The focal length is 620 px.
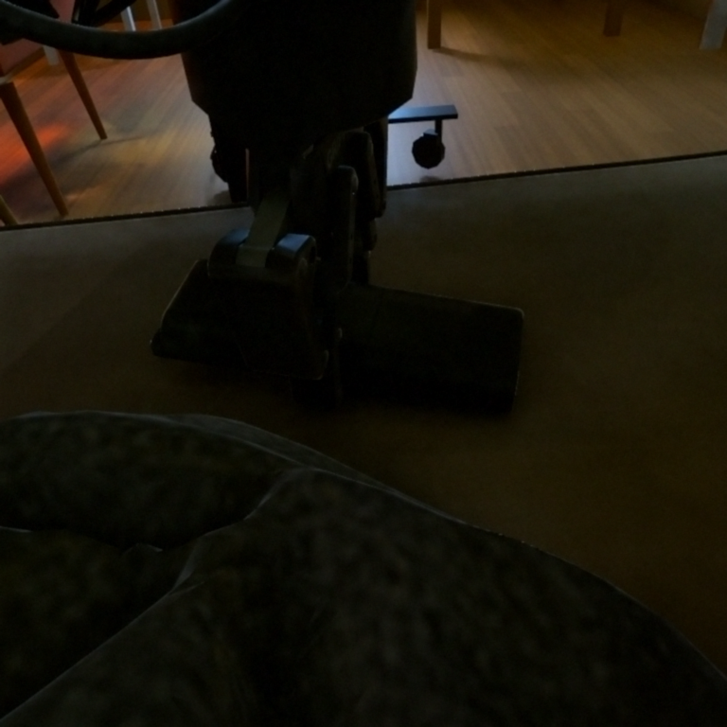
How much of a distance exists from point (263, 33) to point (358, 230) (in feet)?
0.41

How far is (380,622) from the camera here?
0.10 m

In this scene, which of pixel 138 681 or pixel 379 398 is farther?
pixel 379 398

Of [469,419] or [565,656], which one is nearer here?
[565,656]

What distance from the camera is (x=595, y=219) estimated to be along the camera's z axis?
14.60 inches

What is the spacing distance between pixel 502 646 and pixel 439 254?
27.6 centimetres

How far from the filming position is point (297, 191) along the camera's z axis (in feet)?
0.62

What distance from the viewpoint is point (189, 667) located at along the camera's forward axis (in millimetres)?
84

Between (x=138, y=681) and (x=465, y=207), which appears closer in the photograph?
(x=138, y=681)

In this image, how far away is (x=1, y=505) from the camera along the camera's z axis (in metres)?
0.12

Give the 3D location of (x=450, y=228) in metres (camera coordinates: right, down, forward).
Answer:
(0.053, -0.082, 0.378)

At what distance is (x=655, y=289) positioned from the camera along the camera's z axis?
1.031 ft

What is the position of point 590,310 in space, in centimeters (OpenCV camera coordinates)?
(11.2, -2.7, 30.6)

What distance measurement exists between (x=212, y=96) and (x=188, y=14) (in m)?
0.02

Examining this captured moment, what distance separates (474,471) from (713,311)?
0.15 m

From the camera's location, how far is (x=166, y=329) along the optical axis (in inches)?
10.67

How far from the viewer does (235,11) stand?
0.458 feet

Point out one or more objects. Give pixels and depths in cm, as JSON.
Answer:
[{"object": "dark rectangular slab", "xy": [467, 341], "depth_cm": 26.2}]
